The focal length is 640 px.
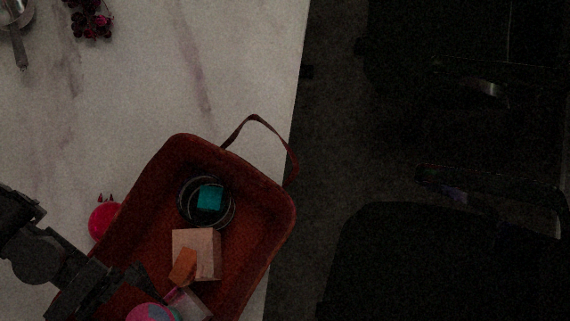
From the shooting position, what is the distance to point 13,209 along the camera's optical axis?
0.84m

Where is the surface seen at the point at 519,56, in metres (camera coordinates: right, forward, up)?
(0.544, 1.482, 0.241)

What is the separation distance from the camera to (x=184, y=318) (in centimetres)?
102.0

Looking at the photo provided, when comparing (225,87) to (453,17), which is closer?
(225,87)

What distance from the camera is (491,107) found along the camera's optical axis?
1468 millimetres

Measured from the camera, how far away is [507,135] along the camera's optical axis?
1882mm

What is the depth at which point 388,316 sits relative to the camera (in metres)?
1.37

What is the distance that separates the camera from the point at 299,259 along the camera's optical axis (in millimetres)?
1830

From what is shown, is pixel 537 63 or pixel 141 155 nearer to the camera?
pixel 141 155

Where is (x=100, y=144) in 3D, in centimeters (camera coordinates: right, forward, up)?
(-34.1, 117.9, 3.0)

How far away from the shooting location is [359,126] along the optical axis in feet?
6.26

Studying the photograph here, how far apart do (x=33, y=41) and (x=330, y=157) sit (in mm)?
933

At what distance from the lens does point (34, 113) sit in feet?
3.93

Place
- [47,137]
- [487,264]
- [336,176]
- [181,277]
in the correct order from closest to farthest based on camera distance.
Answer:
[181,277], [47,137], [487,264], [336,176]

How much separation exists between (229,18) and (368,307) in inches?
26.37

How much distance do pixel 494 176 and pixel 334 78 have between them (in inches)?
32.64

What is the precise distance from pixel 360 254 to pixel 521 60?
58.7cm
